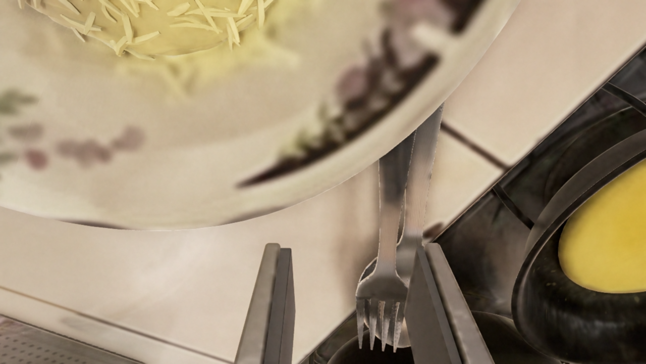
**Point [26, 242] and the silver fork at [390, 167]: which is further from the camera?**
Point [26, 242].

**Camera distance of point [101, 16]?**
4.1 inches.

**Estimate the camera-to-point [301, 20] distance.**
4.2 inches.

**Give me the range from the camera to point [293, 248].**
7.0 inches.

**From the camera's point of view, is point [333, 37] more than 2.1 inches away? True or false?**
True.

